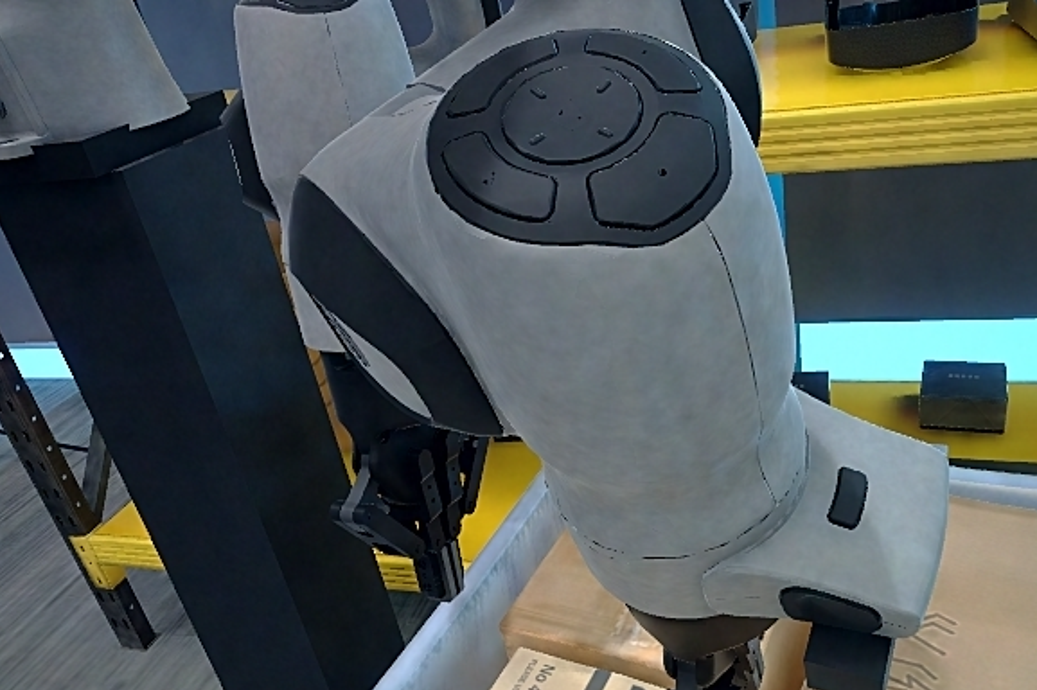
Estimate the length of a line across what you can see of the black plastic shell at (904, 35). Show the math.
Actual size ≈ 13.2 cm
Opposite edges: (825, 35), (977, 35)
Apparent size = 977 - 825 = 152 px
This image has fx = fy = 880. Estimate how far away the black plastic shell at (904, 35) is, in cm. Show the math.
Depth = focal length * actual size / apparent size = 880 * 13.2 / 152 = 76.4 cm
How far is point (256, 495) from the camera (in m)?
0.81
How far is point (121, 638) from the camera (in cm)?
141.8
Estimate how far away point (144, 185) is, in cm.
67.9
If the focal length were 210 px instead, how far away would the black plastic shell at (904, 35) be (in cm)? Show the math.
Depth = focal length * actual size / apparent size = 210 * 13.2 / 152 = 18.2 cm
